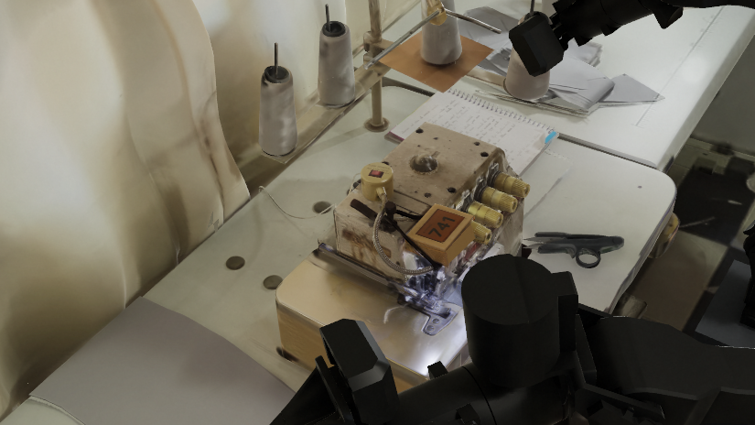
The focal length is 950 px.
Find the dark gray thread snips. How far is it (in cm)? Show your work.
Location: (563, 245)
Edges: (525, 246), (607, 252)
Apparent size = sqrt((607 - 525)^2 + (252 - 246)^2) = 82 px
Real size ≈ 10.3 cm
Depth = focal length * real size / apparent size = 950 * 10.3 / 82 = 119.3 cm
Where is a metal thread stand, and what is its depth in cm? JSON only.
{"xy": [370, 70], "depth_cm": 138.5}
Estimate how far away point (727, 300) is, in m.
1.157
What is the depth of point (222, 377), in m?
1.130
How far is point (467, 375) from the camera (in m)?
0.618
